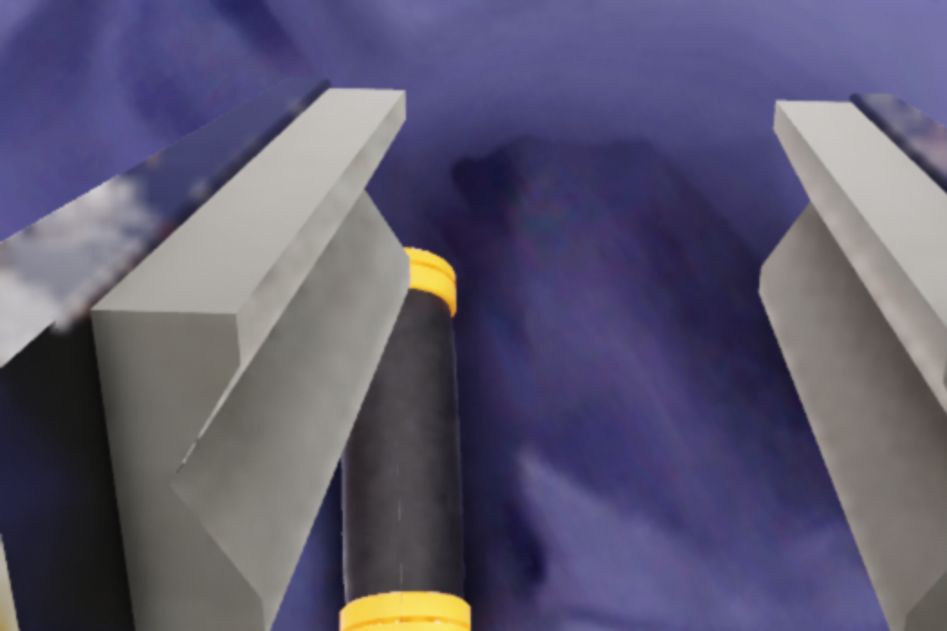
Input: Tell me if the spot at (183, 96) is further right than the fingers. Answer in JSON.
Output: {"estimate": false}
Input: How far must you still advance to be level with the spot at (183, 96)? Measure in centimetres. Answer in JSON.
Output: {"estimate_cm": 6.3}
